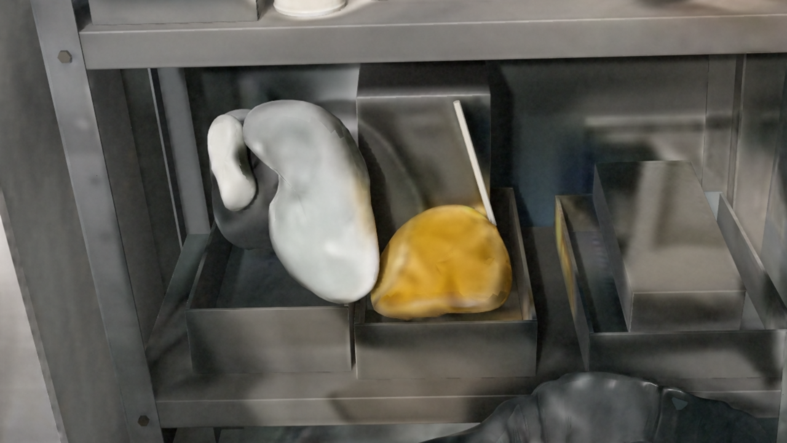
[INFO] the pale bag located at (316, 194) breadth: 9.3 centimetres
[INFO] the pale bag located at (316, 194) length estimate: 18.0 centimetres
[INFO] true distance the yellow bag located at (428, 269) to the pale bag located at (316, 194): 12.0 centimetres
